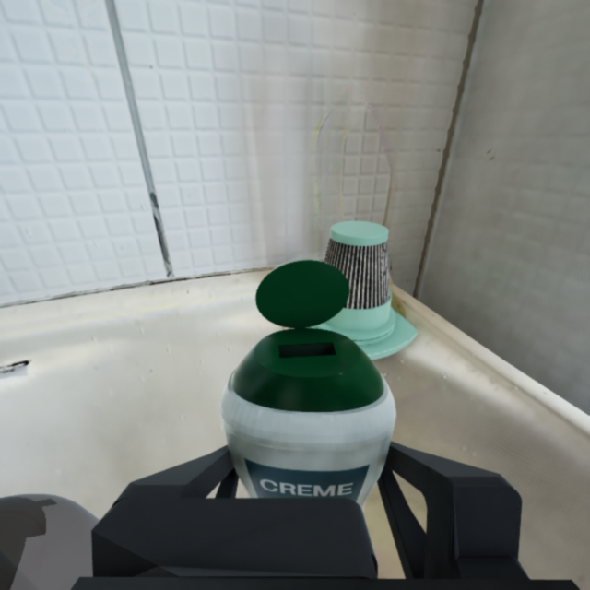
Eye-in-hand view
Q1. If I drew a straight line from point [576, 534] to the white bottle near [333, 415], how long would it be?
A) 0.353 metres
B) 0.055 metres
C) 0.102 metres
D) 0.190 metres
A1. D)

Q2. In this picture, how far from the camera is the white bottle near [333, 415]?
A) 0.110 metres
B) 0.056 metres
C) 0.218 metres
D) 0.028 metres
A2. A)

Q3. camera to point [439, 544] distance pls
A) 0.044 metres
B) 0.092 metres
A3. B)

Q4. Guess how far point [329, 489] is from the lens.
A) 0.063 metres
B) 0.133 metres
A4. B)

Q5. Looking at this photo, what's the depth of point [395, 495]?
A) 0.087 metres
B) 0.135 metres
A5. B)

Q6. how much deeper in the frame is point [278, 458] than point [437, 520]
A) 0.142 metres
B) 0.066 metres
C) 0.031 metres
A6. C)

